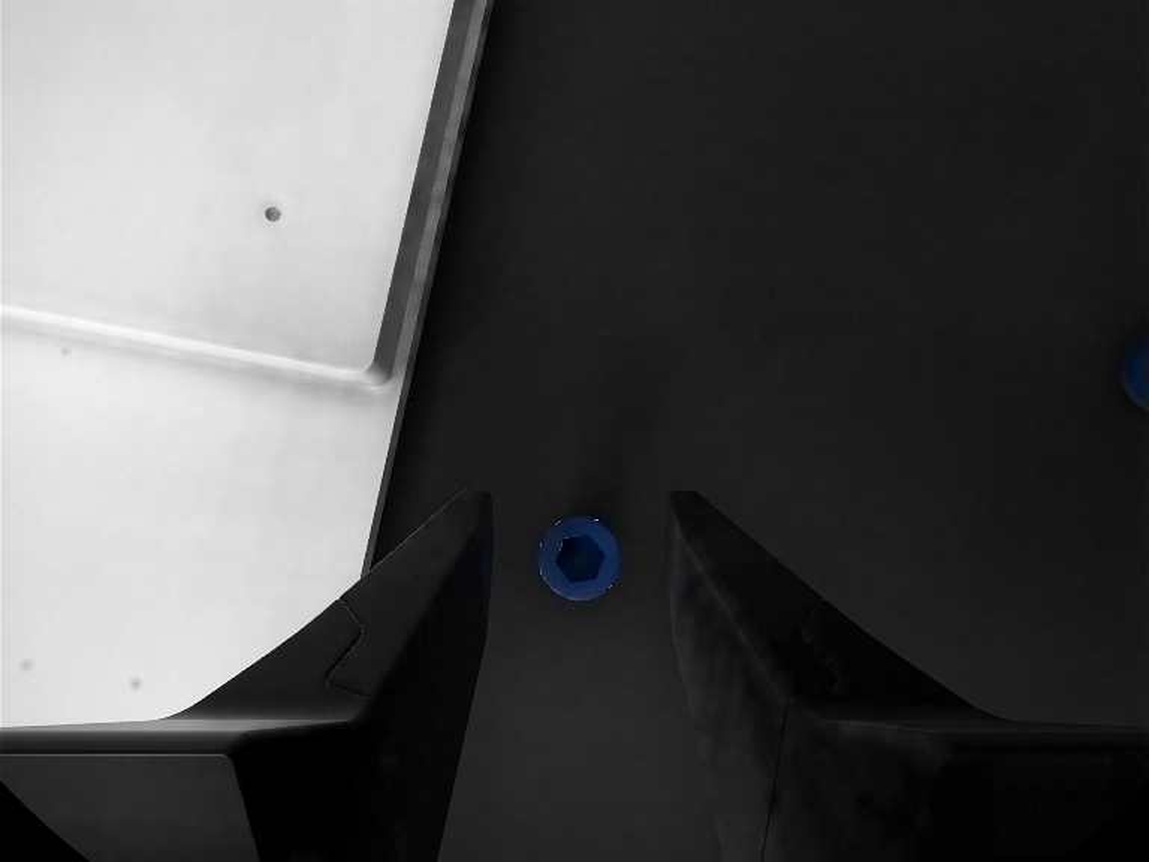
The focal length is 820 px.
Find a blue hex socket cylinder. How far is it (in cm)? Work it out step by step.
Position in the image: (587, 551)
Endpoints: (579, 516), (579, 600)
Size in the image = 600 - 516 = 84 px
Actual size ≈ 1.3 cm
Depth = focal length · actual size / size in the image = 820 · 1.3 / 84 = 12.7 cm
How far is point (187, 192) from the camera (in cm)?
14.2
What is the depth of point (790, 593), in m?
0.089
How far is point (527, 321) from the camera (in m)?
0.160
